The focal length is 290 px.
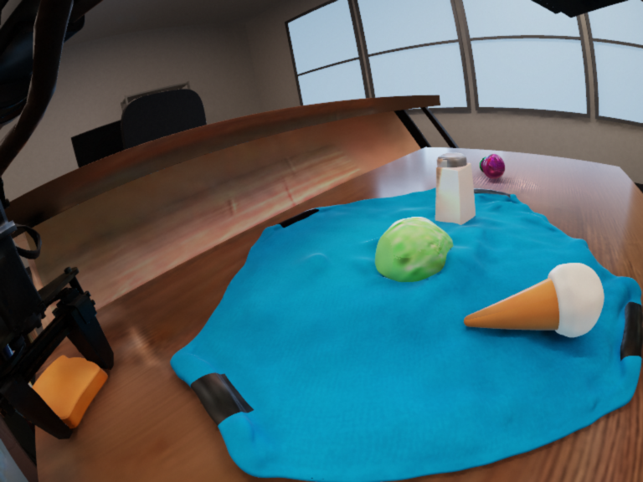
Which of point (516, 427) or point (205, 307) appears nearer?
point (516, 427)

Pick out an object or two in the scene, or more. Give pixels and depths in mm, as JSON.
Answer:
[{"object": "ice cream cone toy", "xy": [582, 304], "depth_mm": 93}, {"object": "purple eggplant", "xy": [495, 165], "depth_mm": 341}, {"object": "white shaker", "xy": [449, 186], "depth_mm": 238}, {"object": "green cabbage toy", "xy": [398, 255], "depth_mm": 186}]

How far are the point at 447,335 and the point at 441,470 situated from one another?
2.86 inches

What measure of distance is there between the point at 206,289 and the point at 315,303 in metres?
0.102

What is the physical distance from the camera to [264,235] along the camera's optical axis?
0.301 m

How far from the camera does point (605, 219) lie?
0.667 feet

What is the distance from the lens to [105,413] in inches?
4.52

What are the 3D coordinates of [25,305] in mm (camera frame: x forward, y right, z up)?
(92, -153, -33)

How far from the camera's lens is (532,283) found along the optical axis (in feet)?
0.506

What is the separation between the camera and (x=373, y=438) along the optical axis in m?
0.093

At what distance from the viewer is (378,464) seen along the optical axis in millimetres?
84

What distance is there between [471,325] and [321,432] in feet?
0.304

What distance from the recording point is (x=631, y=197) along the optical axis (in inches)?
9.18

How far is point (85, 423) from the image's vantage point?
0.349 ft

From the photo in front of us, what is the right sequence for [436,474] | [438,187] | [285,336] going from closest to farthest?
[436,474] → [285,336] → [438,187]

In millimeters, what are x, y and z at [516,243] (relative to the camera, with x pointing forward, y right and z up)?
(199, 157, -2)

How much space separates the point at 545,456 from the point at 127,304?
1.017 ft

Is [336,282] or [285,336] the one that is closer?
[285,336]
